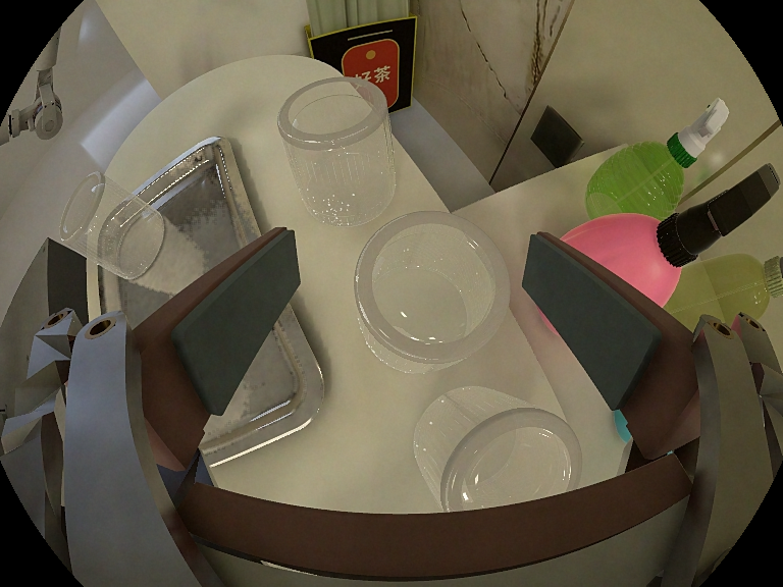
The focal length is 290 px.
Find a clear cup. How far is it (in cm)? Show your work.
Pixel: (413, 278)
Edge pixels: (412, 212), (450, 365)
Apparent span = sqrt((450 - 412)^2 + (365 - 212)^2) = 158 px
True span: about 6.9 cm
Distance from the camera = focal length * true span / apparent span = 290 * 6.9 / 158 = 12.7 cm
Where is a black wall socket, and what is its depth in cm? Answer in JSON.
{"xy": [563, 142], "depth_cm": 40.1}
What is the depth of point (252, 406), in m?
0.194
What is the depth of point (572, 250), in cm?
7.2
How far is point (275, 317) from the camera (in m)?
0.076
